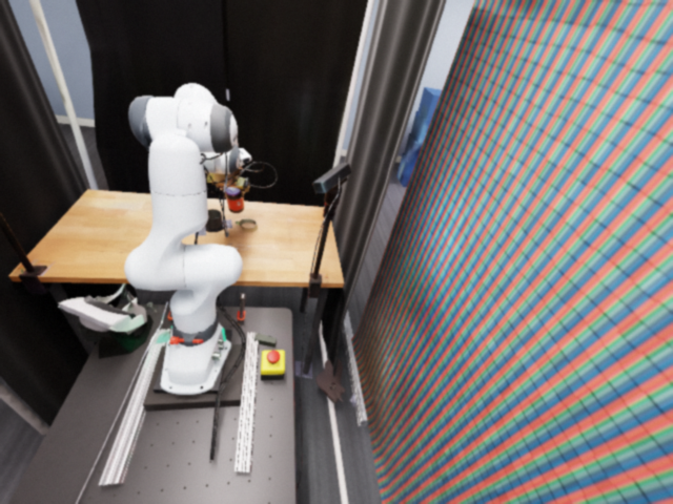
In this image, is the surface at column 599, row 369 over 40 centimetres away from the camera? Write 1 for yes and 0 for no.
1

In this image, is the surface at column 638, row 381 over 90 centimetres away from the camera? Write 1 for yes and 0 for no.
0

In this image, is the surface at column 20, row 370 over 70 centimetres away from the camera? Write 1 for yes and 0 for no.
1

